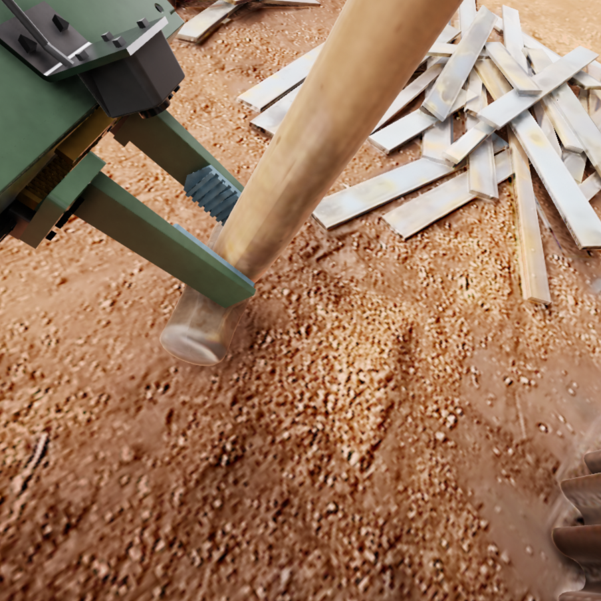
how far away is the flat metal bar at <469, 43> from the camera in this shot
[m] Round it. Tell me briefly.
About 0.51 m.
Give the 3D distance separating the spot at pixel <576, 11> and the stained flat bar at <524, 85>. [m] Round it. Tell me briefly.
Roughly 0.52 m in a straight line.
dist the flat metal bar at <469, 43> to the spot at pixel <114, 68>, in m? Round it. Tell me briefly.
Straight line: 0.57 m.
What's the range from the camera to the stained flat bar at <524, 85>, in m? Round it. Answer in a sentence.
It's 0.46 m away.
